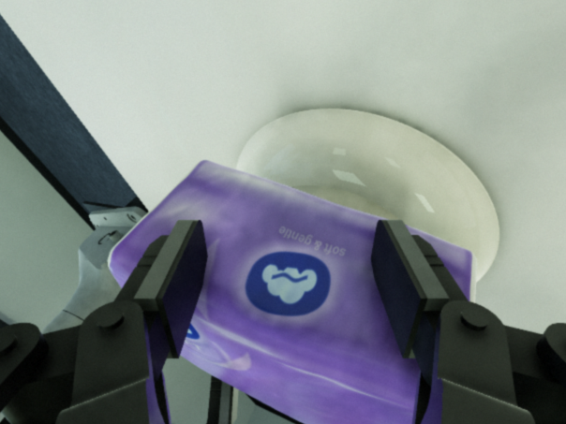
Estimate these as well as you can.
- Could you estimate how far pixel 454,176 is from the camera?
- 158 millimetres.
- How far into the scene is pixel 335,321, counting from the camera?
- 102 millimetres.
- If I'm looking through this camera, how far away is pixel 468,342?
- 62 millimetres.
- At what distance from the camera does pixel 438,310 appear?
- 75 millimetres.
- Which one is closer to the lens, pixel 234,182 or pixel 295,380, in this image?
- Pixel 295,380.
- How far apart, point to point, are pixel 212,256 and pixel 438,310?
- 74 millimetres.
- Distance of pixel 468,342 relative to pixel 234,182?
- 101 millimetres.
- What's the distance to pixel 212,256 from the camera position?
- 114 millimetres.
